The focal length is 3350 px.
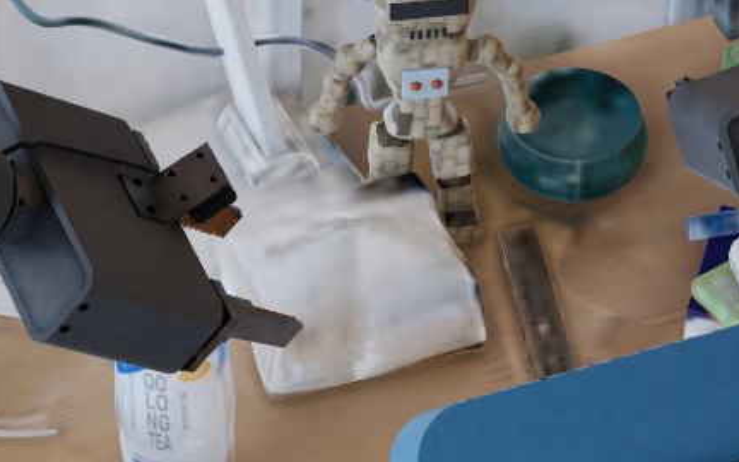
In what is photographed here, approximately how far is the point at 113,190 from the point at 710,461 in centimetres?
52.5

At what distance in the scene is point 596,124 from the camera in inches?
78.34

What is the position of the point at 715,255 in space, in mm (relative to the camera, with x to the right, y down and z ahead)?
(200, 14, 1928)

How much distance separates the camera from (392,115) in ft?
6.310

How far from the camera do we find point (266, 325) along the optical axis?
1.592 meters

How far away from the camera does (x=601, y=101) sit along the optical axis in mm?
2003

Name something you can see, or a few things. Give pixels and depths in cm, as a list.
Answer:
- blue strip (721, 219): 193.4 cm
- dark flat bar (515, 252): 196.0 cm

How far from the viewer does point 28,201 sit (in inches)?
59.11

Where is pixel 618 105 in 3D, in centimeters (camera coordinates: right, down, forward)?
(14.9, -7.5, 200.1)

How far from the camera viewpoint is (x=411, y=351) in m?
1.893

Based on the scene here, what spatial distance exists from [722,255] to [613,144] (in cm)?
10.1

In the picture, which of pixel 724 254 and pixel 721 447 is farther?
pixel 724 254

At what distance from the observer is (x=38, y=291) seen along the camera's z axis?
149.7 centimetres

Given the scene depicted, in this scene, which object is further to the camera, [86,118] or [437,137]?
[437,137]

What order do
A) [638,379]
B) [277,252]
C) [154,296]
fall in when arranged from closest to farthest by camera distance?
[638,379] → [154,296] → [277,252]

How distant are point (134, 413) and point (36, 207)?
9.33 inches

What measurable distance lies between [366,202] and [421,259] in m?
0.060

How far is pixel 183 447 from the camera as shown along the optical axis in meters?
1.724
